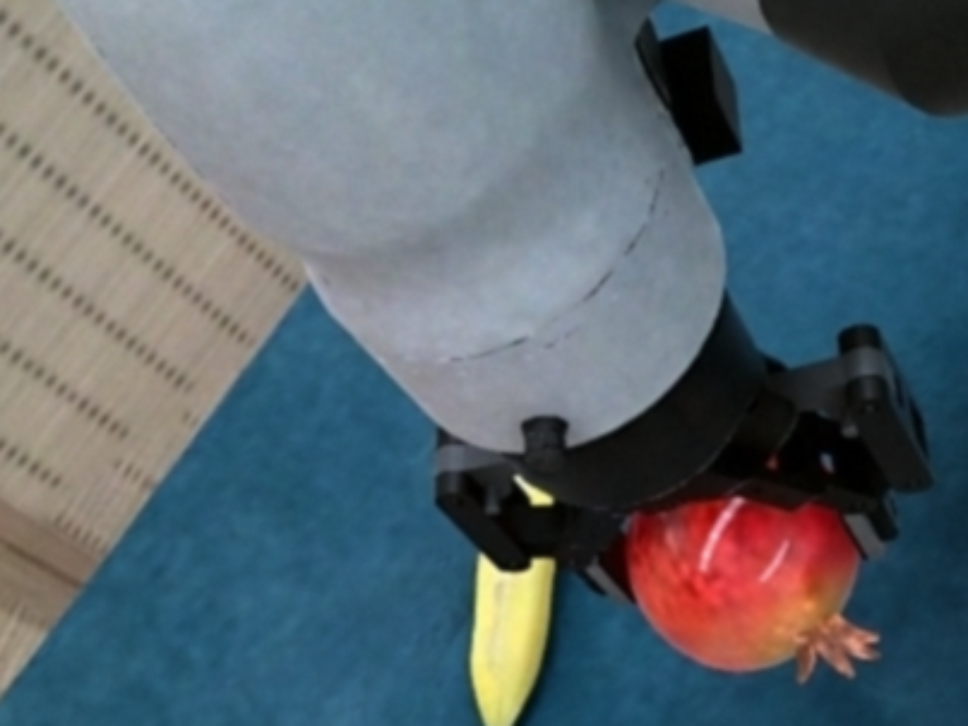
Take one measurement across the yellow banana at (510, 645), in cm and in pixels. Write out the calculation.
Actual size ≈ 3.2 cm
Opposite edges: (473, 642), (544, 648)
Size in pixels = √((544 − 473)² + (648 − 642)²) = 71 px
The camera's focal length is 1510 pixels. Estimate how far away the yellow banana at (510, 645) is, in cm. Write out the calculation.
Distance from the camera = focal length × actual size ÷ size in pixels = 1510 × 3.2 ÷ 71 = 68.1 cm
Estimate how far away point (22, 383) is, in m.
1.12
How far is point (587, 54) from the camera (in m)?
0.29
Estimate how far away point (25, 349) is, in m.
1.11
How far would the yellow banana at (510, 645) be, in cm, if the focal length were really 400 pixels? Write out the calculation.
Distance from the camera = focal length × actual size ÷ size in pixels = 400 × 3.2 ÷ 71 = 18.0 cm
